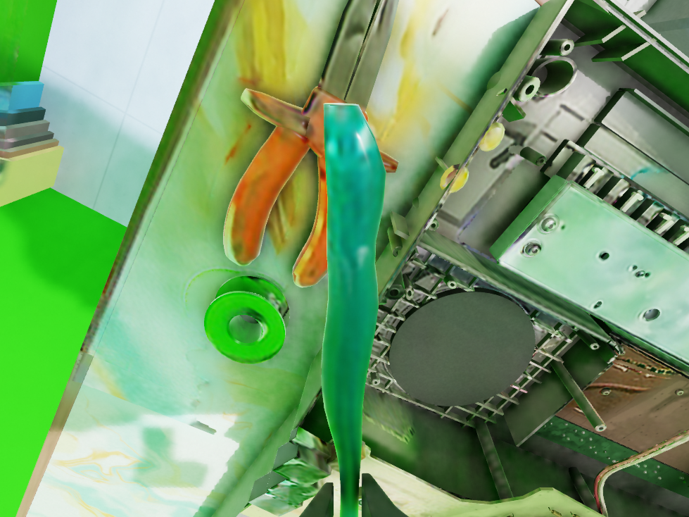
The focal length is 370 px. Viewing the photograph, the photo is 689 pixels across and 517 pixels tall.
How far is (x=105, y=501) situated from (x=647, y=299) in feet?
1.454

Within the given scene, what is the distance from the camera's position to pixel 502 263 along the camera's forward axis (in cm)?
18.1

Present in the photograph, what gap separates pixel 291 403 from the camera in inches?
10.57

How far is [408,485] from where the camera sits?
200 millimetres

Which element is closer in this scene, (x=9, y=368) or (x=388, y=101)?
(x=388, y=101)

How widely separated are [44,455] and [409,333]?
0.315m

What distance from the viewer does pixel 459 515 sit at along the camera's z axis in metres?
0.213

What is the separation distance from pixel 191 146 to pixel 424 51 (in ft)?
0.396

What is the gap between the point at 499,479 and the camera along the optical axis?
0.741ft

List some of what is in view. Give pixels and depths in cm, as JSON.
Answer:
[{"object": "pliers", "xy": [362, 78], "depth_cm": 15.7}]

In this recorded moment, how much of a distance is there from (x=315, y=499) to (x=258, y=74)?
17.2 cm

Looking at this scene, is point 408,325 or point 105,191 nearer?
point 408,325

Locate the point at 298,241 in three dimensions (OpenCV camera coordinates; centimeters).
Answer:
(-2.6, -0.9, 20.9)

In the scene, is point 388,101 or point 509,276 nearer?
point 388,101

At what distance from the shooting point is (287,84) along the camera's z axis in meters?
0.172

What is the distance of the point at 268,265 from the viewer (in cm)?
21.7

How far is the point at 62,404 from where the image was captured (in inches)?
10.77

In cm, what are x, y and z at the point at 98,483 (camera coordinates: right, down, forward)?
(-21.1, 19.4, 31.8)
